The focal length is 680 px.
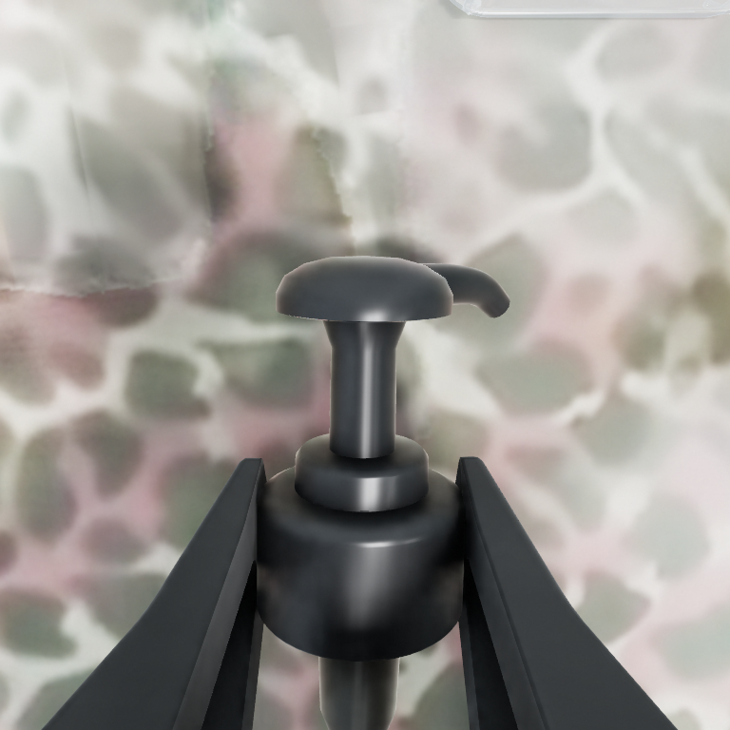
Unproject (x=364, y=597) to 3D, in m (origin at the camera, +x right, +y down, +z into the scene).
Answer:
(0.000, 0.030, 0.086)

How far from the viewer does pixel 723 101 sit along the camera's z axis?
14.2 cm

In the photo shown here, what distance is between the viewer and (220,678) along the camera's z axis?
3.75 inches

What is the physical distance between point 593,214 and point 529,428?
0.047 metres

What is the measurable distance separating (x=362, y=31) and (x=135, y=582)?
124 mm

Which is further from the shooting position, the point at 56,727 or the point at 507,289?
the point at 507,289

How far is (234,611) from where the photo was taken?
0.086 m

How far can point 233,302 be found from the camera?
0.462 feet

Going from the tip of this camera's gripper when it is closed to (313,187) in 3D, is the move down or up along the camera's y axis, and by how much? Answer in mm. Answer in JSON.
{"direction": "up", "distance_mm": 55}

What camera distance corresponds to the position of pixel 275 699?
14.7 cm

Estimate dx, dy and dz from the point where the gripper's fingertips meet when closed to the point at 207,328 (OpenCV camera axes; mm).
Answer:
(-32, -26, 31)

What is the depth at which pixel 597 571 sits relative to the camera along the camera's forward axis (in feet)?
0.485

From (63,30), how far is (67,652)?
0.128 m

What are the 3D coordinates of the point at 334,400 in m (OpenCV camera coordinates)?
(-0.004, 0.005, 0.094)

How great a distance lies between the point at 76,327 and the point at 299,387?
0.048 metres

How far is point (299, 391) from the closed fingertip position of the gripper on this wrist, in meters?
0.037

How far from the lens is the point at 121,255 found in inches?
5.48

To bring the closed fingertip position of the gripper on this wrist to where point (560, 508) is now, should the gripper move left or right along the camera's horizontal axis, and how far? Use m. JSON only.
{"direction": "right", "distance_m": 0.043}

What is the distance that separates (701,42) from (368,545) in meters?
0.126

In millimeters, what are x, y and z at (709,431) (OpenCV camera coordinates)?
(74, 14, 147)

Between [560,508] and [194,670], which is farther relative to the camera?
[560,508]

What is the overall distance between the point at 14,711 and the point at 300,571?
0.327ft

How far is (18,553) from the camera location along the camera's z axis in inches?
5.62

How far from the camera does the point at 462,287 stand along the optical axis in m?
0.102

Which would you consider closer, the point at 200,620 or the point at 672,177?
the point at 200,620
